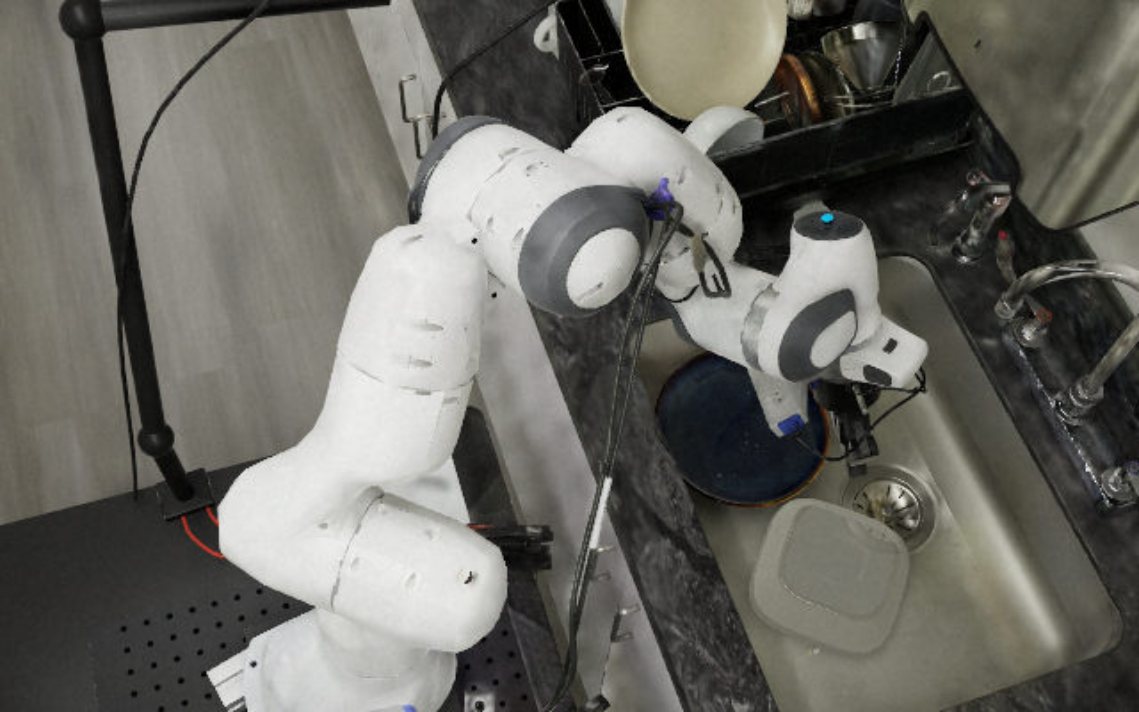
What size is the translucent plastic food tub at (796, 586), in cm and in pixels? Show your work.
True size: about 17.5 cm
Opposite edges: (758, 553), (902, 601)
Size in the image = sqrt((902 - 758)^2 + (601 - 553)^2) = 152 px
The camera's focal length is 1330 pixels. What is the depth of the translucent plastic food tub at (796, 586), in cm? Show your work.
Depth = focal length * true size / size in the image = 1330 * 17.5 / 152 = 153.1 cm
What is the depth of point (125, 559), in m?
1.533
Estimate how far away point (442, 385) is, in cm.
100.8
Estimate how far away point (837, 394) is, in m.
1.430
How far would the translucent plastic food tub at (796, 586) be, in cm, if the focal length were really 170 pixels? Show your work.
Depth = focal length * true size / size in the image = 170 * 17.5 / 152 = 19.6 cm
